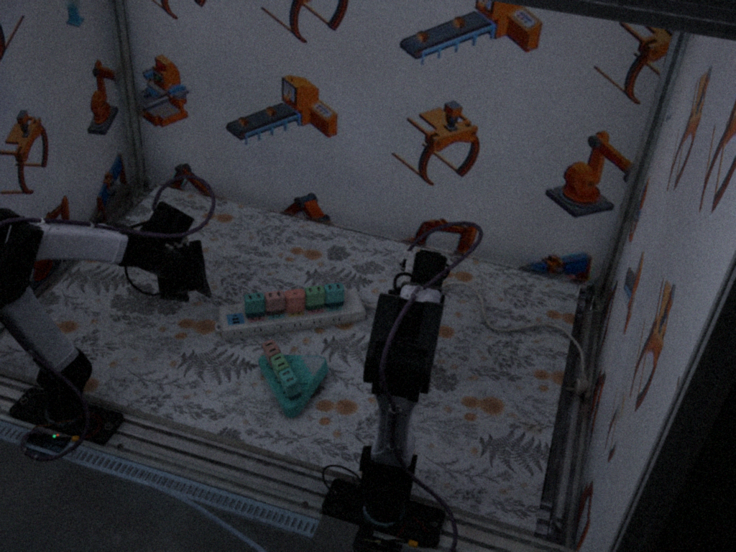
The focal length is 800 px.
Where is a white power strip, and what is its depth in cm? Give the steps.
Pixel: (287, 322)
Edge pixels: (214, 324), (365, 304)
Size in the image = √((365 - 214)² + (324 - 304)²) = 152 px
Real size ≈ 32.2 cm
Depth = focal length · real size / size in the image = 800 · 32.2 / 152 = 169.5 cm
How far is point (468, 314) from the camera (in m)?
1.769
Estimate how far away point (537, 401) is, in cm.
157.6
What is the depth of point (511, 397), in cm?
158.0
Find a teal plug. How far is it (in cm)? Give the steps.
Pixel: (291, 389)
Edge pixels: (283, 370), (297, 398)
Size in the image = √((297 - 283)² + (398 - 370)²) = 31 px
Real size ≈ 5.9 cm
Depth = focal length · real size / size in the image = 800 · 5.9 / 31 = 152.3 cm
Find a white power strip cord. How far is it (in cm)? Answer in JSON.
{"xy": [578, 384], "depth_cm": 164.2}
